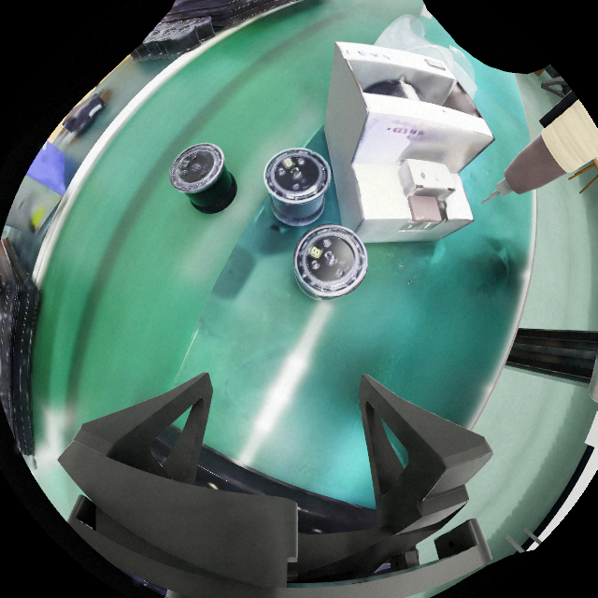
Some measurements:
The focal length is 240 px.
1. Camera distance of the white box seen at (405, 179)?
1: 31.5 cm
2: 19.6 cm
2
2. Could you estimate how far the black motor housing seen at (195, 169) is from the camera?
1: 7.3 cm
2: 13.0 cm
3: 23.1 cm
4: 4.1 cm
3
3. Between the surface at (356, 450) and the dark housing seen at (308, 170), which is further from where the shot was taken?
1: the dark housing seen at (308, 170)
2: the surface at (356, 450)
2
4. i need the depth for the surface at (519, 413)
1: 98.8 cm
2: 181.3 cm
1
